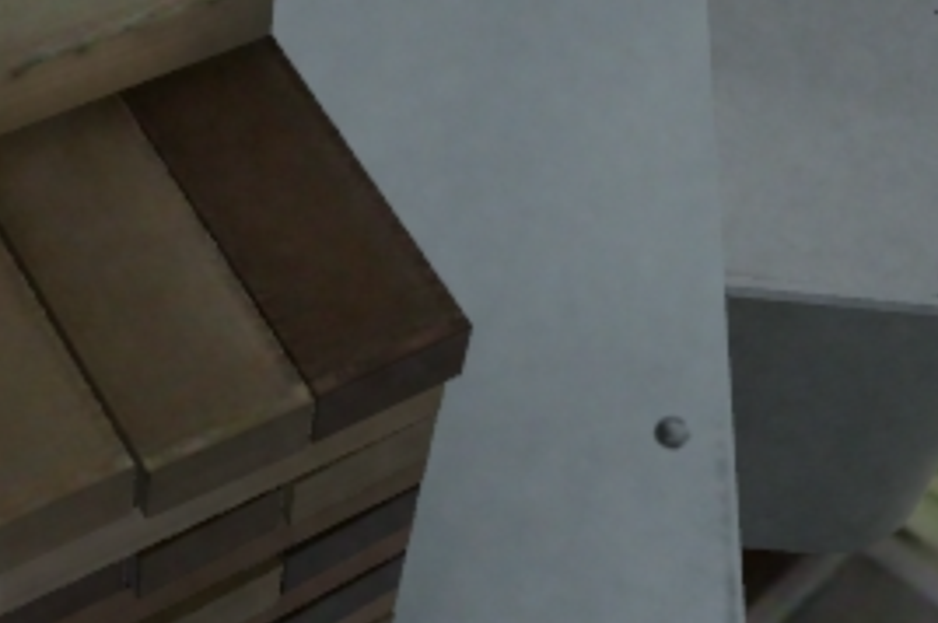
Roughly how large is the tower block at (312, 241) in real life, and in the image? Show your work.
Real span: about 5.4 cm
Edge pixels: (211, 56), (401, 402)
Span in the image = sqrt((401 - 211)^2 + (402 - 56)^2) = 395 px
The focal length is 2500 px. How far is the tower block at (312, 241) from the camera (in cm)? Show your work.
Depth = focal length * real span / span in the image = 2500 * 5.4 / 395 = 34.2 cm
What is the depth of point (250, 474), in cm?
31.4
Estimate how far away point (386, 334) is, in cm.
31.6
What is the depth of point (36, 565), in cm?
30.5
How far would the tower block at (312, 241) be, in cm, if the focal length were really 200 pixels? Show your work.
Depth = focal length * real span / span in the image = 200 * 5.4 / 395 = 2.7 cm
